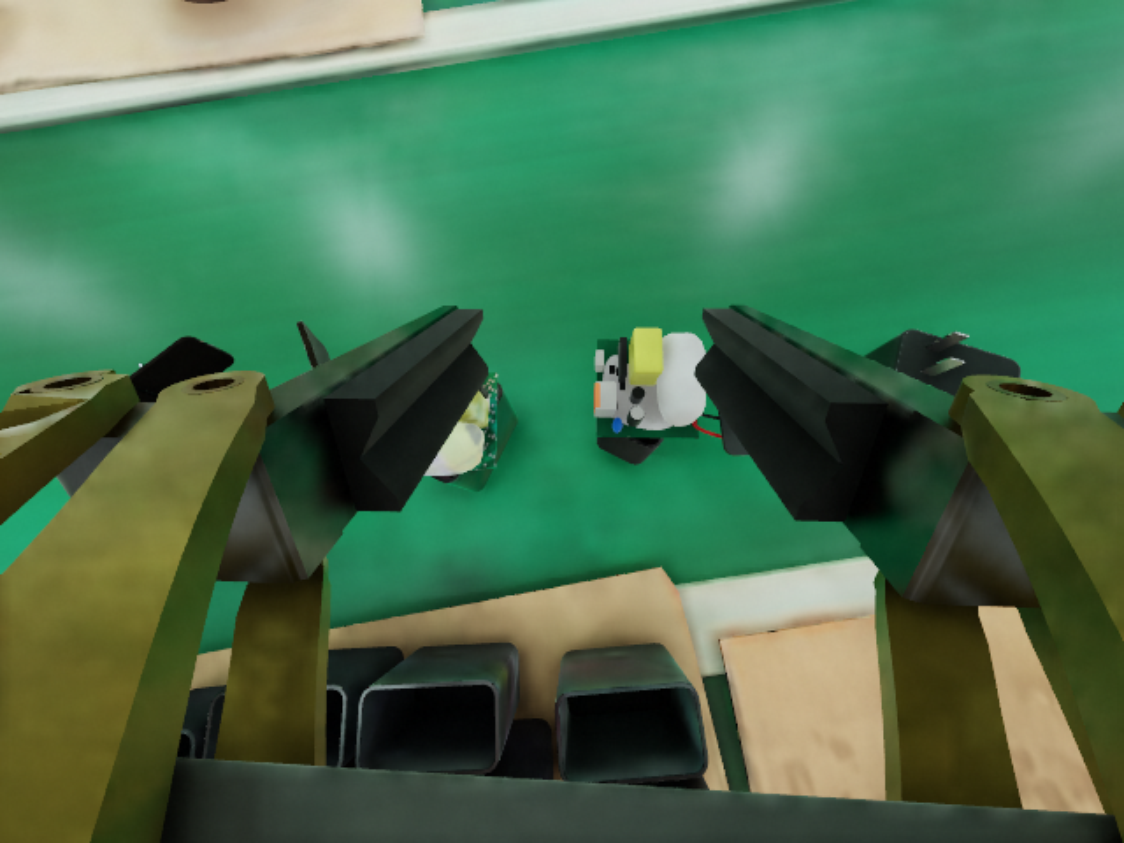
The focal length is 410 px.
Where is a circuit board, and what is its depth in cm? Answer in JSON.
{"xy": [666, 408], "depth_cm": 17.3}
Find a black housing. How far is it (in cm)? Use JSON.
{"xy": [445, 719], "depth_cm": 18.8}
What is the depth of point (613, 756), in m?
0.159
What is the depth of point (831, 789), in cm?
18.4
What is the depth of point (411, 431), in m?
0.077
